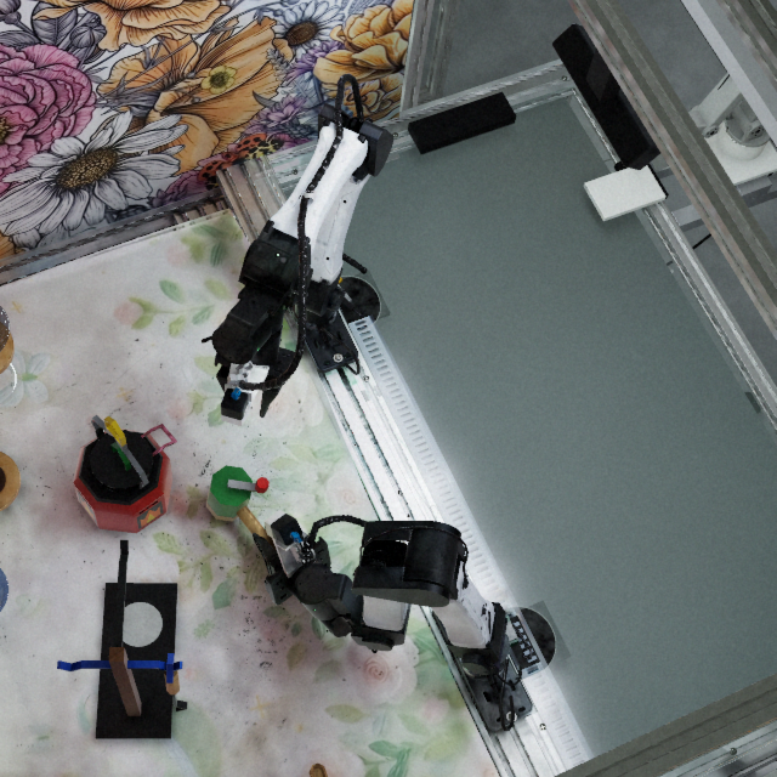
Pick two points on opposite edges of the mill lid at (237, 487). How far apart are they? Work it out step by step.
Real span: about 8.0 cm
Opposite edges: (211, 484), (264, 491)
Apparent span = sqrt((264 - 211)^2 + (491 - 484)^2) = 53 px
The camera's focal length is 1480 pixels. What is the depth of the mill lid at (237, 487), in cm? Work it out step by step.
Distance from the camera = focal length * real span / apparent span = 1480 * 8.0 / 53 = 223.4 cm
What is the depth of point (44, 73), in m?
2.07
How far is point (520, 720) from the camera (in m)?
2.12
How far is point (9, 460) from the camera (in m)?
2.19
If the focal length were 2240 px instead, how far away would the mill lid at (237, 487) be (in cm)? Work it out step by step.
Distance from the camera = focal length * real span / apparent span = 2240 * 8.0 / 53 = 338.1 cm
